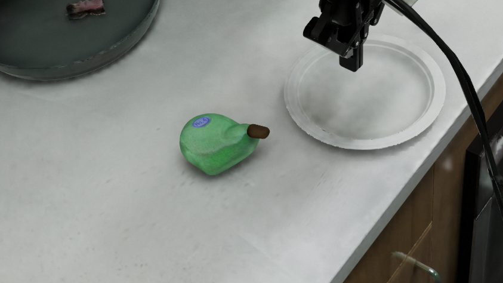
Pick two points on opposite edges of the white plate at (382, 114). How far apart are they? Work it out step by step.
True span ≈ 17.5 cm
Edge pixels: (287, 110), (443, 76)
Apparent span = sqrt((443 - 287)^2 + (110 - 76)^2) = 160 px
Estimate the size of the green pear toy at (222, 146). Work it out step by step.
True span ≈ 7.5 cm
Edge pixels: (180, 135), (249, 154)
Apparent span = sqrt((249 - 180)^2 + (154 - 135)^2) = 72 px
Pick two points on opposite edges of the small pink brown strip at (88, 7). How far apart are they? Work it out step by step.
True span ≈ 4.9 cm
Edge pixels: (66, 12), (104, 4)
Apparent span = sqrt((104 - 66)^2 + (12 - 4)^2) = 39 px
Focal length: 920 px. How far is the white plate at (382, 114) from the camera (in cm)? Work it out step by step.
Distance from the camera = focal length * true span / apparent span = 920 * 17.5 / 160 = 100.6 cm
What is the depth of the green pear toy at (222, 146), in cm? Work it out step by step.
Distance from the camera = focal length * true span / apparent span = 920 * 7.5 / 72 = 95.8 cm
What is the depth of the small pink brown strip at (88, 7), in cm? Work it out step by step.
Distance from the camera = focal length * true span / apparent span = 920 * 4.9 / 39 = 115.6 cm
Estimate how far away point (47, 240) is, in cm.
94.5
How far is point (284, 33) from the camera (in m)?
1.119
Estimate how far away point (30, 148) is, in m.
1.040
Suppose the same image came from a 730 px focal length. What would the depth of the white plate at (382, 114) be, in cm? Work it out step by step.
Distance from the camera = focal length * true span / apparent span = 730 * 17.5 / 160 = 79.8 cm
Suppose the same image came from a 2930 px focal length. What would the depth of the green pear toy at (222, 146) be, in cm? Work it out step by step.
Distance from the camera = focal length * true span / apparent span = 2930 * 7.5 / 72 = 305.2 cm
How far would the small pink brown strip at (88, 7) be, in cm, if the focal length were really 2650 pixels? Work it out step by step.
Distance from the camera = focal length * true span / apparent span = 2650 * 4.9 / 39 = 332.9 cm
